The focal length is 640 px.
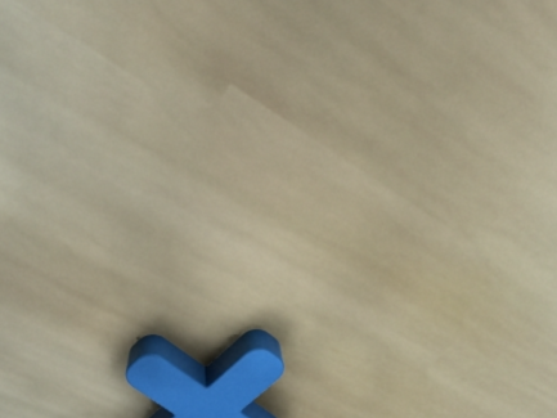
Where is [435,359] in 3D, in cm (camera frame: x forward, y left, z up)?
(17.0, -4.1, -4.0)

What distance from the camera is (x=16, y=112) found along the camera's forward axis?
0.425 feet

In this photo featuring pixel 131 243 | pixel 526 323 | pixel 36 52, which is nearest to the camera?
pixel 36 52

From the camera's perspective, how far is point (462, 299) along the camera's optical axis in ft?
0.53

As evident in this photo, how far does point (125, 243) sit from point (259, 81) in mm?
48

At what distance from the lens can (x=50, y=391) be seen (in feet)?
0.53

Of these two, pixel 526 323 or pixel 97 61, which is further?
pixel 526 323

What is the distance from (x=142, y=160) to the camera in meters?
0.14

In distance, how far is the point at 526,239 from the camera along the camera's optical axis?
0.515ft

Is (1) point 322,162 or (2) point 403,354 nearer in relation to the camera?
(1) point 322,162

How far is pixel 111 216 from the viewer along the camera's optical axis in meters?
0.14

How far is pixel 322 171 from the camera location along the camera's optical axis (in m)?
0.14

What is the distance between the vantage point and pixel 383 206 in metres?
0.15

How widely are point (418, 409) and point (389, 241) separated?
0.181ft

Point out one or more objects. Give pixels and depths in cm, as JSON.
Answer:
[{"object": "blue cross", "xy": [187, 398], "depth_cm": 15.5}]

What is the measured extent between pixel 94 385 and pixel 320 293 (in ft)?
0.21

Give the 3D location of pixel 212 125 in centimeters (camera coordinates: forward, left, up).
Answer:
(13.6, 1.4, 1.8)

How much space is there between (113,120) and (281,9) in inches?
1.61
